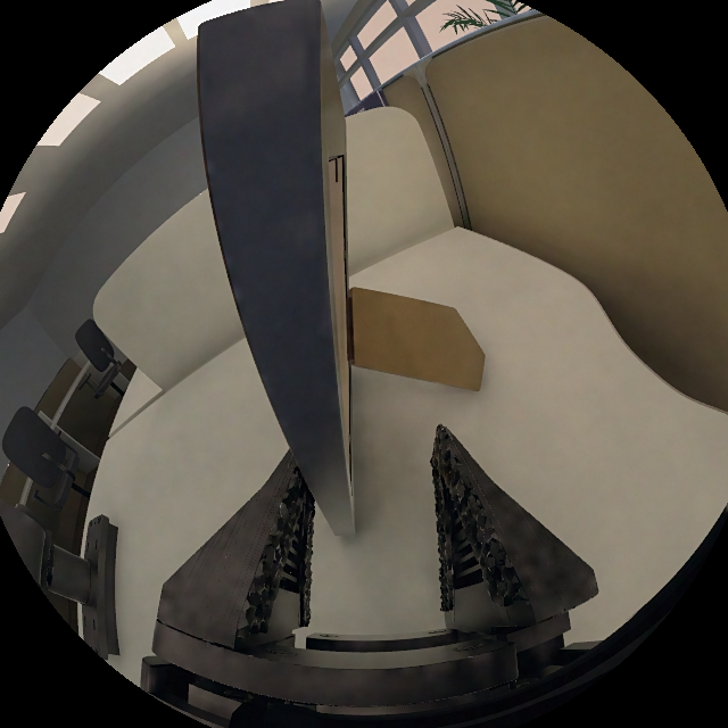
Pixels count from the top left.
**Tell me how far into the scene the spot at (208, 406) sits, measured from the camera.**
Around 29.5 cm.

**Checking: how far is the spot at (190, 545) from my camera right now?**
About 16.9 cm.

**depth of the spot at (148, 530)**
Estimated at 19.2 cm.

**Distance of the spot at (643, 328) from the lens?**
16.5 cm or so.

